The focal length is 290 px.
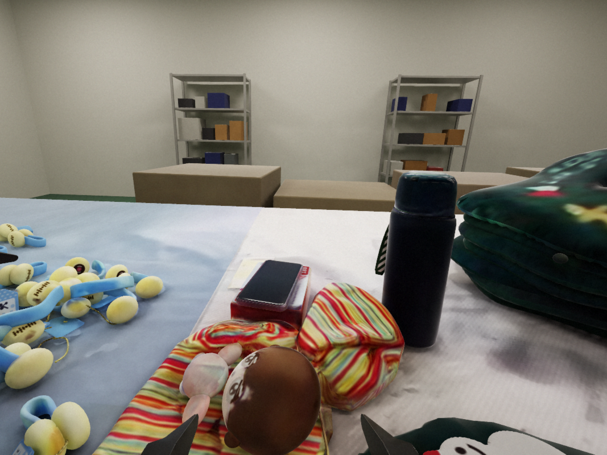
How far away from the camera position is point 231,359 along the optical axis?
320 millimetres

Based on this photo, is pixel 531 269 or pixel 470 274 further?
pixel 470 274

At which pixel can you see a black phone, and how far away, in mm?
(268,292), 435 mm

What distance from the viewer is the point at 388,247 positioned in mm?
439

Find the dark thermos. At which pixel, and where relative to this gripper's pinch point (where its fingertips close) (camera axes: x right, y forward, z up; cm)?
(412, 303), offset (16.3, 25.7, -0.3)

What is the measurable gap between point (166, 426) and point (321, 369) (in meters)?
0.170

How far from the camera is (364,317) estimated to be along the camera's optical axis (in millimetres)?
404

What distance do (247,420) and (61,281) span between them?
437 mm

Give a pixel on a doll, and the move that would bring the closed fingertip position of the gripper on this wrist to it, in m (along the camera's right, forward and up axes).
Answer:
(275, 382), offset (-0.013, 0.106, -0.040)

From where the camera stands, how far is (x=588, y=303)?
1.526 ft

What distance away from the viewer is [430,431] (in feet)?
0.915

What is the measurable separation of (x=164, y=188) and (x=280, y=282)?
1.501 meters

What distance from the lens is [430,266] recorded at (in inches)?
15.73

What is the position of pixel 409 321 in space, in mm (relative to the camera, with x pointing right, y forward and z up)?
(148, 428, -134)

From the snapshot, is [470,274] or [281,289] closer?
[281,289]

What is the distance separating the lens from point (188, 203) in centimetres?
170.9

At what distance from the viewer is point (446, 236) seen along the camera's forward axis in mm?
390

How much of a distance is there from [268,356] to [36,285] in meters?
0.410

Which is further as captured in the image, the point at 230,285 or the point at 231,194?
the point at 231,194

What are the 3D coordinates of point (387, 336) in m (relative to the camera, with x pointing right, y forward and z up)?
(0.107, 0.390, -0.143)
